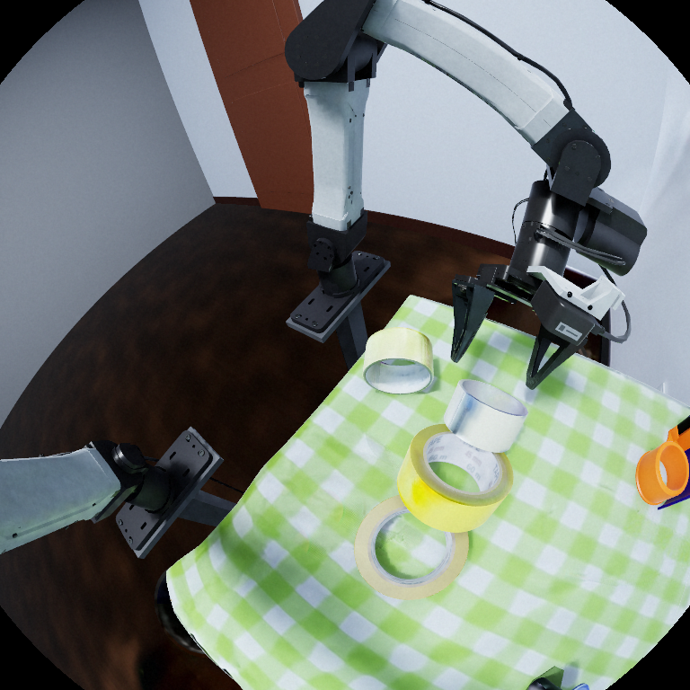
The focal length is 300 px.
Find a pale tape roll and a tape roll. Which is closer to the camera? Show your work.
Pale tape roll: at (407, 349), depth ≈ 31.5 cm
Tape roll: at (486, 412), depth ≈ 25.1 cm
Depths: 25.1 < 31.5
Closer: tape roll
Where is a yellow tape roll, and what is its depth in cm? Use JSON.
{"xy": [433, 510], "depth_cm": 21.6}
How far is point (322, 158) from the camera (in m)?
0.300
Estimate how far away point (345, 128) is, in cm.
25.8
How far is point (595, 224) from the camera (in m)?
0.194
